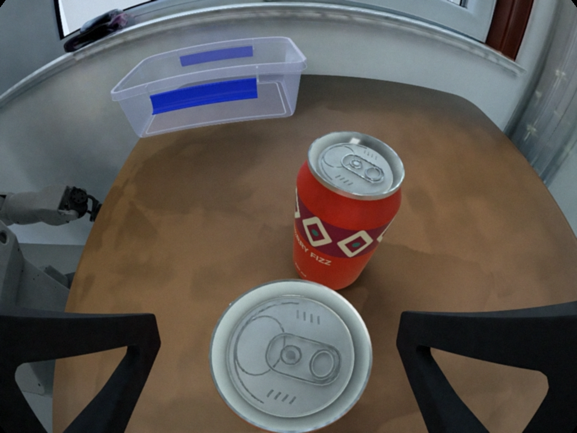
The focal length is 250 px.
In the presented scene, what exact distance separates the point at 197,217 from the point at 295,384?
0.713ft

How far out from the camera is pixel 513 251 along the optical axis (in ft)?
0.74

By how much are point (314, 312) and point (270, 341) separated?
0.062ft

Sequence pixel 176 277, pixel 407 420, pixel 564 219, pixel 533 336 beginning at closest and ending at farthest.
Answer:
pixel 533 336 < pixel 407 420 < pixel 176 277 < pixel 564 219

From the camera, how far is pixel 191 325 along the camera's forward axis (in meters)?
0.18

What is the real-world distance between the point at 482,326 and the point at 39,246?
6.375 feet

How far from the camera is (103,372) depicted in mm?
146

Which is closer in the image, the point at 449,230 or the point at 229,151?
the point at 449,230

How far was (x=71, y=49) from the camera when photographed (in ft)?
1.04

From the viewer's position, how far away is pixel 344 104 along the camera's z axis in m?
0.41

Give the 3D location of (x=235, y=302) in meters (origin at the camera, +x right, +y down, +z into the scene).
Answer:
(-0.018, 0.030, 0.081)

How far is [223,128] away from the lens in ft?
1.17

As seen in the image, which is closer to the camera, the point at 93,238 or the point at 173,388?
the point at 173,388

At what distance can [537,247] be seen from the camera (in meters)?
0.23

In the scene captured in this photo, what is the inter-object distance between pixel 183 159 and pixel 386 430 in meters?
0.38

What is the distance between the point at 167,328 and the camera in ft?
0.59

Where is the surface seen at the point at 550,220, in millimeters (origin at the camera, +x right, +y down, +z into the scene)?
(467, 7, 257)
